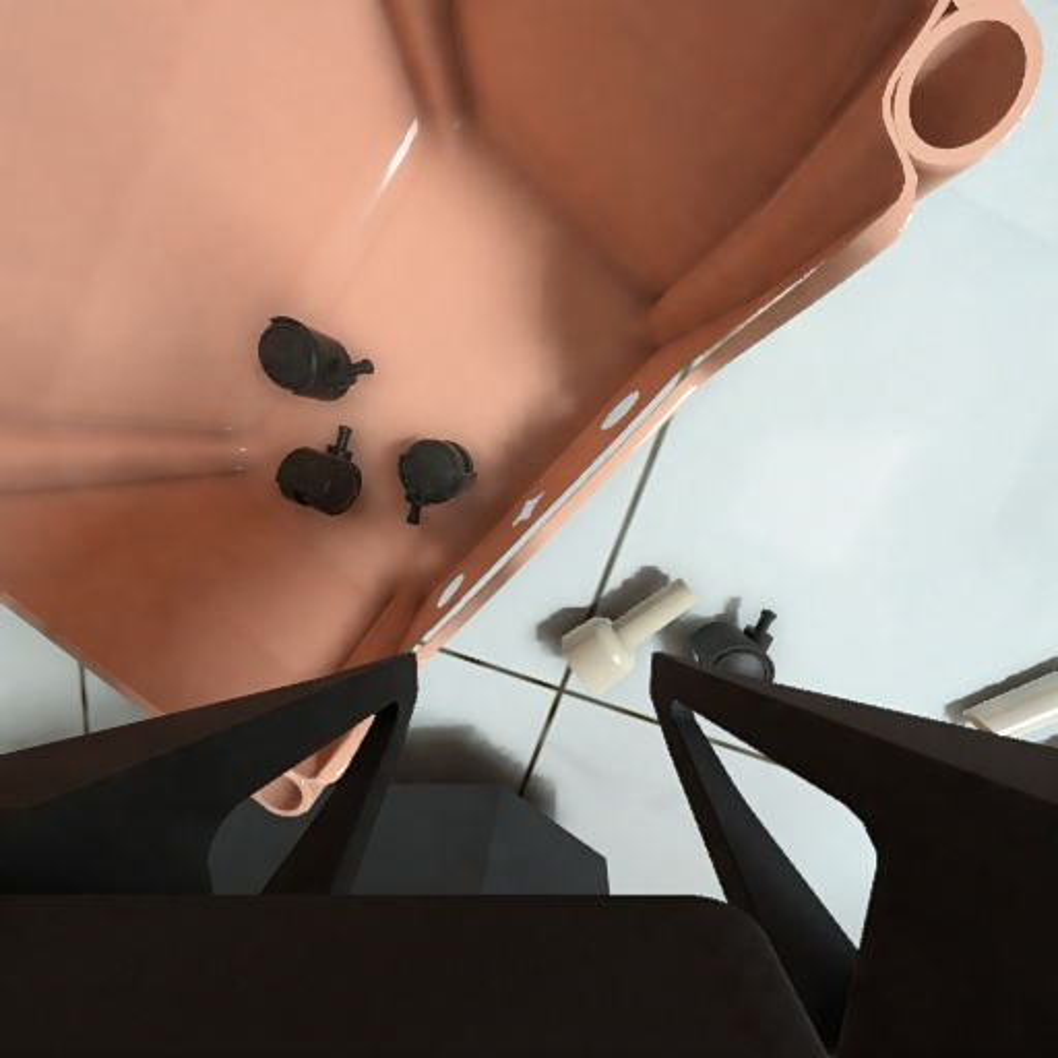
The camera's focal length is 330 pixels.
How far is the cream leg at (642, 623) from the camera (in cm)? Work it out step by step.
Physical size ≈ 8.5 cm
Opposite edges: (572, 671), (692, 591)
Apparent size = sqrt((692 - 572)^2 + (671 - 591)^2) = 144 px
Distance from the camera = focal length * physical size / apparent size = 330 * 8.5 / 144 = 19.5 cm
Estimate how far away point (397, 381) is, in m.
0.205
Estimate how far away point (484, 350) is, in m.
0.195
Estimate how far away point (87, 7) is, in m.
0.096
